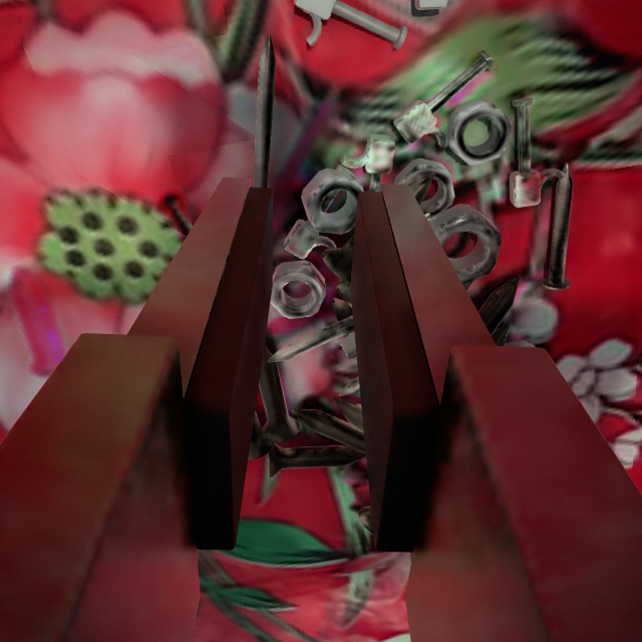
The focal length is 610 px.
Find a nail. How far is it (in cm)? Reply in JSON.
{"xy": [258, 180], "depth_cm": 10.3}
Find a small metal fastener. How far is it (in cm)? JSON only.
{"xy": [415, 123], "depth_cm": 9.7}
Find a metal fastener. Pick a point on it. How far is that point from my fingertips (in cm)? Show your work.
Where the fingertips would meet: pixel (313, 240), depth: about 8.5 cm
Metal fastener: pixel (482, 153), depth: about 10.0 cm
Ahead = object depth - fingertip depth = 10.0 - 8.5 = 1.5 cm
Right of the fingertips: about 2.7 cm
Down from the fingertips: about -1.6 cm
Distance = sqrt(ahead^2 + right^2 + down^2) = sqrt(1.5^2 + 2.7^2 + (-1.6)^2) = 3.5 cm
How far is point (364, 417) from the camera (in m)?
0.061
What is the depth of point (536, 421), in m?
0.033
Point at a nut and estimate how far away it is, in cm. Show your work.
Position in the image: (315, 195)
Edge pixels: (322, 231), (338, 170)
Size in the image = sqrt((338 - 322)^2 + (231 - 170)^2) = 63 px
Physical size: about 1.0 cm
Distance from the camera = focal length * physical size / size in the image = 610 * 1.0 / 63 = 9.7 cm
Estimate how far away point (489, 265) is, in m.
0.109
